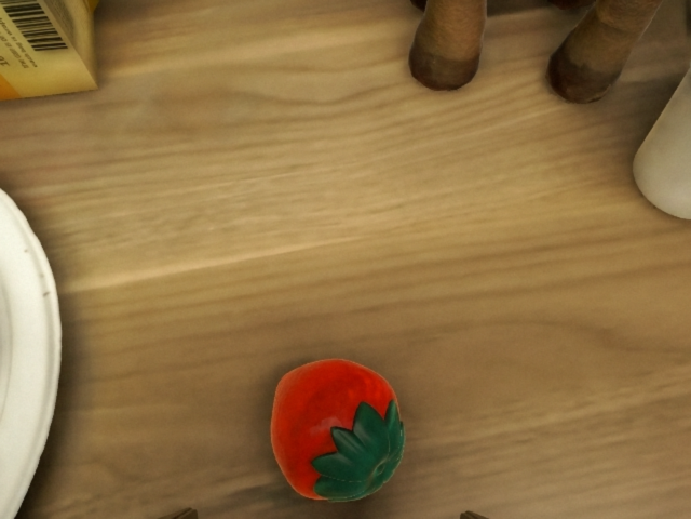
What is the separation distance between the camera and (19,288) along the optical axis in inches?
7.87

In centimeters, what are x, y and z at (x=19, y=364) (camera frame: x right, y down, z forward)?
(-11.1, 3.6, 18.9)

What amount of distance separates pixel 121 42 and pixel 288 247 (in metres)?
0.14

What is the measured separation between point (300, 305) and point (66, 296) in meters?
0.09

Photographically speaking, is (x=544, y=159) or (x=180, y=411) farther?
(x=544, y=159)

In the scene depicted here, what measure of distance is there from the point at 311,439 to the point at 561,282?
127 millimetres

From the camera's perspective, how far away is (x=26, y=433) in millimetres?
182

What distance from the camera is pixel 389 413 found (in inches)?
6.78

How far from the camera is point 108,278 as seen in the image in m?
0.23

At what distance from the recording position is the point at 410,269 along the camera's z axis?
0.23m

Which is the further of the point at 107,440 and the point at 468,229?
the point at 468,229

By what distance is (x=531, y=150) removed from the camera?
0.834 feet

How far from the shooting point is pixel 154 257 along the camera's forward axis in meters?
0.23

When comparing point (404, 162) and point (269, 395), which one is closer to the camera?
point (269, 395)

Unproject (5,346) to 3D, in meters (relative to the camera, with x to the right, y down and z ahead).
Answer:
(-0.121, 0.031, 0.199)

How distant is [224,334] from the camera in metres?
0.22

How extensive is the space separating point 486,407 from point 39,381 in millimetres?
159
